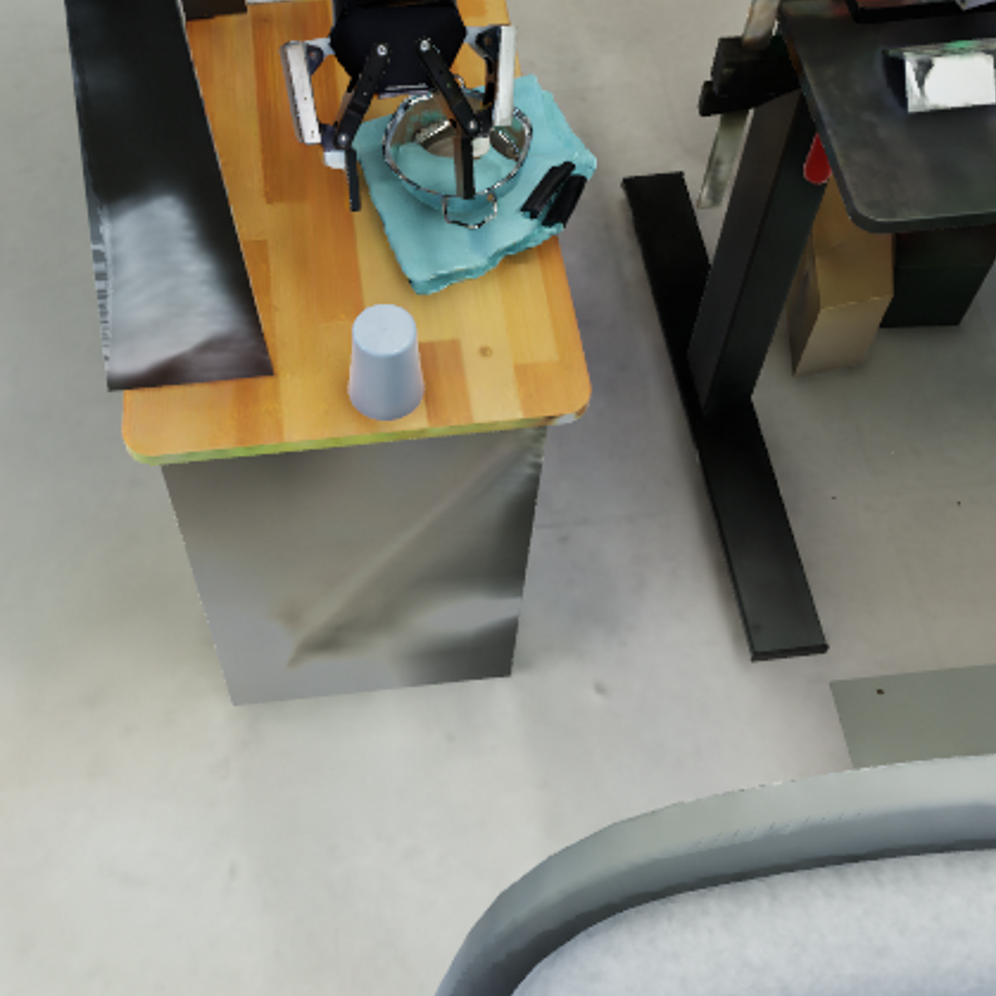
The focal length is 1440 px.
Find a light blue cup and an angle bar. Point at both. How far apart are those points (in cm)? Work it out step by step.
Light blue cup: pixel (398, 386), depth ≈ 87.6 cm
Angle bar: pixel (982, 74), depth ≈ 85.1 cm
Gap across the image ≈ 39.2 cm
Depth gap = 87.6 - 85.1 = 2.5 cm
Total distance = sqrt(gap across the image^2 + depth gap^2) = sqrt(39.2^2 + 2.5^2) = 39.3 cm
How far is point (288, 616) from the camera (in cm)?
123.1
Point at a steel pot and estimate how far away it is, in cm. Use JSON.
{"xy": [514, 139], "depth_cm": 100.5}
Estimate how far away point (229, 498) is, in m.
1.045
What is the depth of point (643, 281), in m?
1.661
